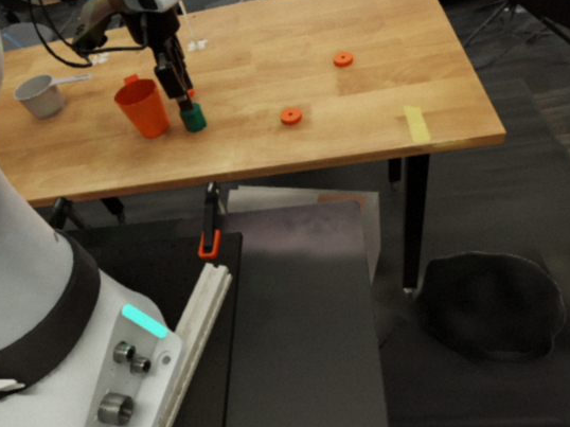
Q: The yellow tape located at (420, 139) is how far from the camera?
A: The z-distance from the camera to the yellow tape located at (420, 139) is 633 mm.
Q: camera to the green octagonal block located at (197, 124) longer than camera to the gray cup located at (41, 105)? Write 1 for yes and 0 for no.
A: 0
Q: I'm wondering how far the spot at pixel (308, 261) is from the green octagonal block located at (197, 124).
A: From the green octagonal block located at (197, 124) to the spot at pixel (308, 261) it is 369 mm.
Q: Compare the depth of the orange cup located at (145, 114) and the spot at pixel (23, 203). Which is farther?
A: Of the orange cup located at (145, 114) and the spot at pixel (23, 203), the more distant from the viewpoint is the orange cup located at (145, 114).
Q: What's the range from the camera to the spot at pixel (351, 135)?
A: Relative to the camera, the spot at pixel (351, 135) sits at a depth of 669 mm.
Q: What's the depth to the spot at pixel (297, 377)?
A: In camera coordinates, the spot at pixel (297, 377) has a depth of 419 mm.
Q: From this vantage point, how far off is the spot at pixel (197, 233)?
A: Seen from the camera, the spot at pixel (197, 233) lies at a depth of 558 mm.
